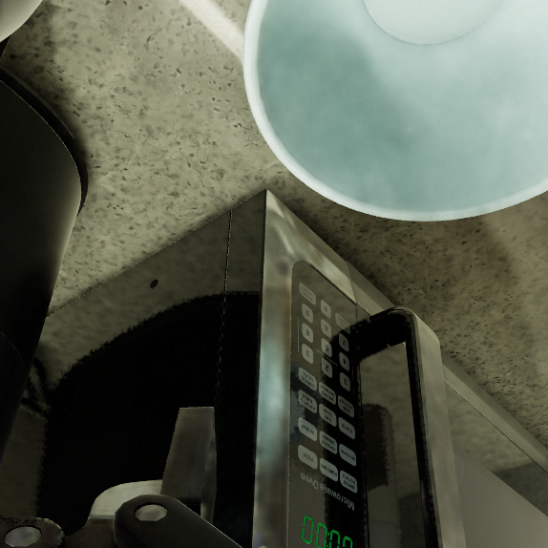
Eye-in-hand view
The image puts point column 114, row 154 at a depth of 479mm.
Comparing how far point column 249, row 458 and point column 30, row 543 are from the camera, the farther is point column 249, row 458.
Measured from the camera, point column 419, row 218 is 402mm away.
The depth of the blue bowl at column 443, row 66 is 415mm.
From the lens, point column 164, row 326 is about 477mm away.
